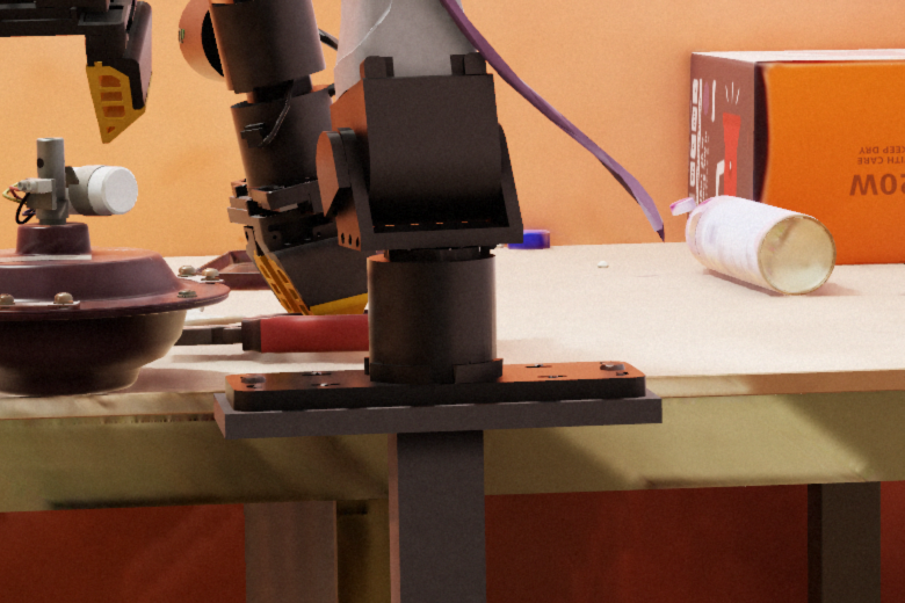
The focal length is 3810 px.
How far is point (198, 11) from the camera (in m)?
2.173
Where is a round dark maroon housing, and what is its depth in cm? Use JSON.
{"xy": [50, 296], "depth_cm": 193.2}
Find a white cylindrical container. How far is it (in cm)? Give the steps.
Location: (777, 256)
Endpoints: (753, 284), (778, 207)
Size in pixels = √((778 − 753)² + (284 − 207)²) = 81 px
Physical size ≈ 5.3 cm
Distance from the camera = focal length × physical size / size in pixels = 3810 × 5.3 / 81 = 249.3 cm
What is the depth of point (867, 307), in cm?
231.2
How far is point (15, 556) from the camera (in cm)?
279.5
